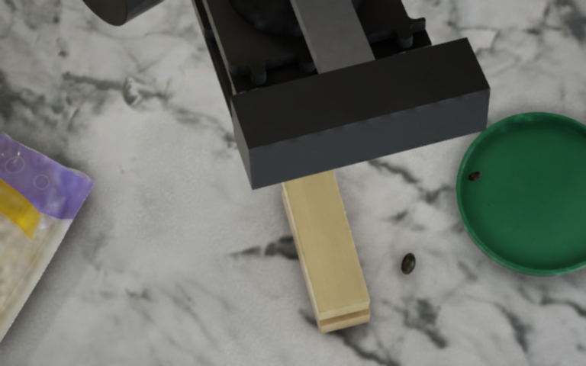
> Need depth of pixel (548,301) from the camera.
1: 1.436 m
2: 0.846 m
2
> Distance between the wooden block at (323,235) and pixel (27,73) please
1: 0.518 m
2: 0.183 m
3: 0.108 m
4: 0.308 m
2
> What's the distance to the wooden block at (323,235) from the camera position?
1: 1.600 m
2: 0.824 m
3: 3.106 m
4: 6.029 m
2
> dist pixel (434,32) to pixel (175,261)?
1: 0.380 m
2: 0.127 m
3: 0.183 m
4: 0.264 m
3
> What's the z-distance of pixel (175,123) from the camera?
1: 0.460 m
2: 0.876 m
2
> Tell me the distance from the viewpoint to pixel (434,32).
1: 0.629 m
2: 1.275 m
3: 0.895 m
3
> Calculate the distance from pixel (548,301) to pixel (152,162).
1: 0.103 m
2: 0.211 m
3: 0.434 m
2
